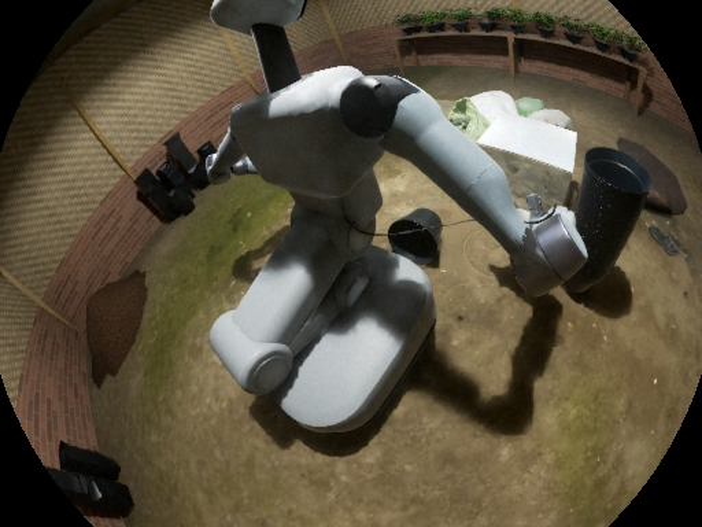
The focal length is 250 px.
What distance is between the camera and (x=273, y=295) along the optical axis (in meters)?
0.557

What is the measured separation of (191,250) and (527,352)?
2.243 metres

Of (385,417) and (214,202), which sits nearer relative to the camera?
(385,417)

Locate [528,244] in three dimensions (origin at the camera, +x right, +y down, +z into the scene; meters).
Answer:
(0.237, -0.025, 0.281)

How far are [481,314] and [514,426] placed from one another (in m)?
0.425

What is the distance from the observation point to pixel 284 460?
2.386ft

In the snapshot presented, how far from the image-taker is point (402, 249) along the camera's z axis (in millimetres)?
1100

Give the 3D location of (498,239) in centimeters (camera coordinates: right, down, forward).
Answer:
(20.4, -3.3, 30.9)

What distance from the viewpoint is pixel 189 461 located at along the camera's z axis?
0.781 m

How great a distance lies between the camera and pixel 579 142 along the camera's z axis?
114.9 centimetres

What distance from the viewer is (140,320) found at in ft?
5.018

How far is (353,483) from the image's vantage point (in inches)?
24.65

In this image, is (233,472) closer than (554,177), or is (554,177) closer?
(554,177)

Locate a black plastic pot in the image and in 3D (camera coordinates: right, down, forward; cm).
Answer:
(608, 164), at (79.2, -30.6, 44.6)

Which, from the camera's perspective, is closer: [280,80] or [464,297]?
[280,80]

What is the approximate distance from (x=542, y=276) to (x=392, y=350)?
16.46 inches

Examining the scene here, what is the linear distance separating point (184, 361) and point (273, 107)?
1384mm

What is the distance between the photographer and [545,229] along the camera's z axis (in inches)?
10.92
